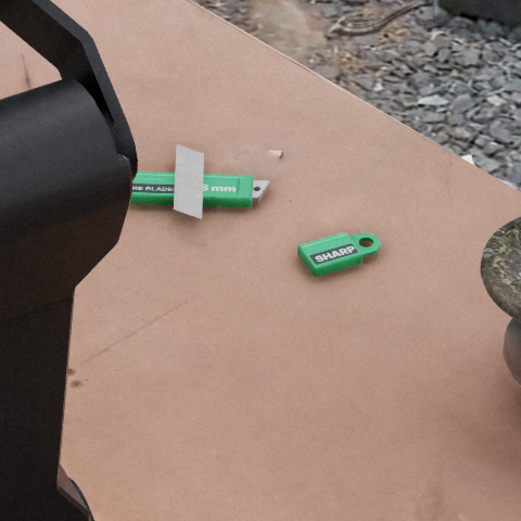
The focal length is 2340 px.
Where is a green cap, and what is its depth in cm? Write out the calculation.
Pixel: (330, 257)
Endpoints: (302, 262), (379, 239)
Apparent size = sqrt((379 - 302)^2 + (262 - 239)^2) = 80 px
Physical size ≈ 5.2 cm
Depth = focal length * physical size / apparent size = 2340 * 5.2 / 80 = 152.1 cm
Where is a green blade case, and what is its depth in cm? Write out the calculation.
Pixel: (215, 188)
Endpoints: (203, 190), (266, 192)
Apparent size = sqrt((266 - 203)^2 + (192 - 190)^2) = 63 px
Physical size ≈ 4.1 cm
Depth = focal length * physical size / apparent size = 2340 * 4.1 / 63 = 152.3 cm
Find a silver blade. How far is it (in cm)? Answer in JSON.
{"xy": [190, 178], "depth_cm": 149.0}
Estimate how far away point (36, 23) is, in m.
0.901
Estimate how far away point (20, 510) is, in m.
1.039
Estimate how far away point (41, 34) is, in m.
0.906
